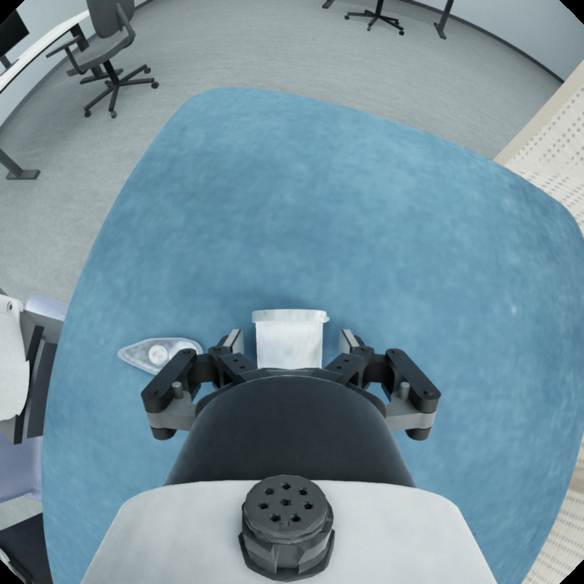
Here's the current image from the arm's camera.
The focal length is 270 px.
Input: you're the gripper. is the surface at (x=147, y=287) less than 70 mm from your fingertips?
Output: no
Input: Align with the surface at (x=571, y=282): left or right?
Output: Right, judging by the image.
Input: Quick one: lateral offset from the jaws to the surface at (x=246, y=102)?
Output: It's 63 mm to the left.
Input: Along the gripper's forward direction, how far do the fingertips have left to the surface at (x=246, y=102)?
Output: It's 162 mm.
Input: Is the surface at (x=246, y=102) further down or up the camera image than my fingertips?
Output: The surface at (x=246, y=102) is further up in the camera image.
